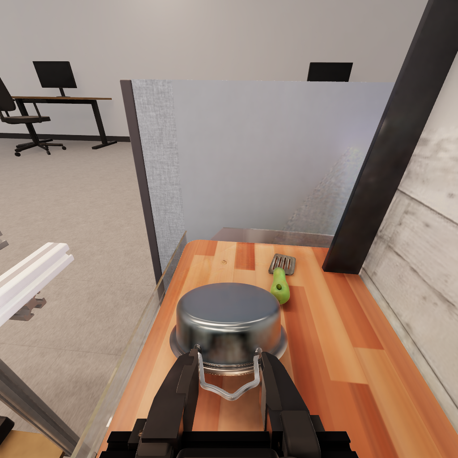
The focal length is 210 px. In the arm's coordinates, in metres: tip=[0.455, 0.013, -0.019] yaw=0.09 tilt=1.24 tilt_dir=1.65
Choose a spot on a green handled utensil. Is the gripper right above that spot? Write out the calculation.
Green handled utensil: pixel (279, 286)
Spot straight below the gripper: (227, 408)
Error right in the image ≈ 0.056 m
Error up in the image ≈ 0.098 m
Image right, in the arm's axes = (cos(yaw), sin(yaw)) = (cos(0.09), sin(0.09)) = (0.996, 0.090)
Image up, in the arm's axes = (-sin(yaw), cos(yaw)) = (-0.090, 0.996)
Move = error right · image right + error up · image up = 0.056 · (0.996, 0.090) + 0.098 · (-0.090, 0.996) = (0.047, 0.103) m
New position = tip + move = (0.455, 0.013) + (0.047, 0.103) = (0.502, 0.116) m
Length of the move = √(0.047² + 0.103²) = 0.113 m
Lined up (within 0.02 m)? 0.113 ≥ 0.02, so no
